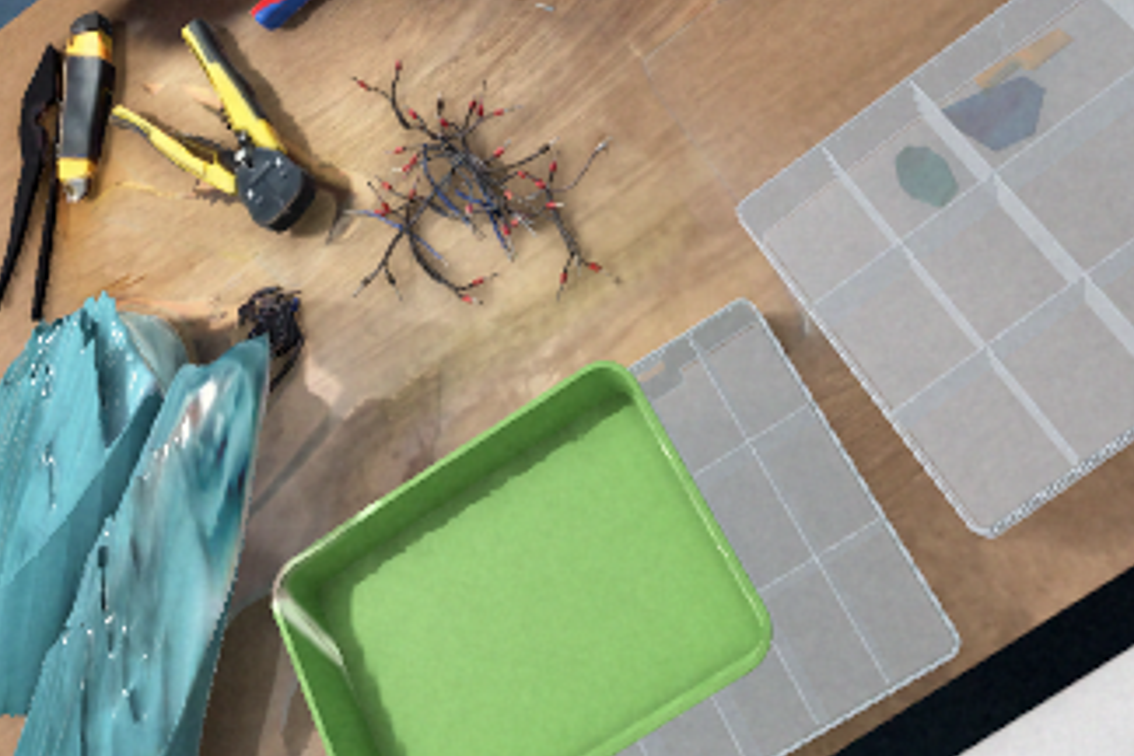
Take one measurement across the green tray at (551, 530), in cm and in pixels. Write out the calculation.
Actual size ~ 24.3 cm
Opposite edges: (318, 733), (703, 497)
Size in pixels = sqrt((703 - 318)**2 + (733 - 497)**2) = 452 px
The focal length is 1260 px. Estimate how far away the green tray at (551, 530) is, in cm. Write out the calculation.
Depth = focal length * actual size / size in pixels = 1260 * 24.3 / 452 = 67.7 cm
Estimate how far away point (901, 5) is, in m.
0.78
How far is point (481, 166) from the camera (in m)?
0.84
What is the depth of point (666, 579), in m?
0.67
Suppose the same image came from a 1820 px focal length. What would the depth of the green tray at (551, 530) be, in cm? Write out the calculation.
Depth = focal length * actual size / size in pixels = 1820 * 24.3 / 452 = 97.8 cm
